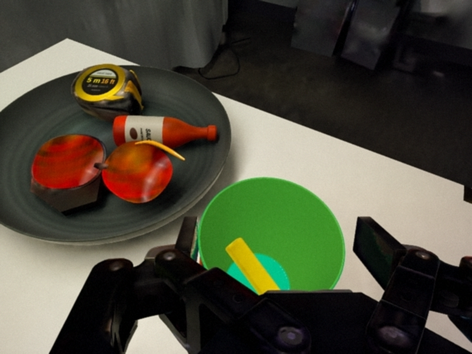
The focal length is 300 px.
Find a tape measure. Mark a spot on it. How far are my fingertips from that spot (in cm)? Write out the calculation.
Where the fingertips would meet: at (273, 222), depth ≈ 17.5 cm
Tape measure: at (106, 99), depth ≈ 32.7 cm
Ahead = object depth - fingertip depth = 32.7 - 17.5 = 15.2 cm
Right of the fingertips ≈ -16.3 cm
Down from the fingertips ≈ -11.1 cm
Total distance = sqrt(ahead^2 + right^2 + down^2) = sqrt(15.2^2 + (-16.3)^2 + (-11.1)^2) = 24.9 cm
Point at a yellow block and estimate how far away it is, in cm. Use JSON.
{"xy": [252, 270], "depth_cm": 20.1}
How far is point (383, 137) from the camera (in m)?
1.513
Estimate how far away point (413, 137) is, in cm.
152.6
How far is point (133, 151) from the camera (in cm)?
28.7
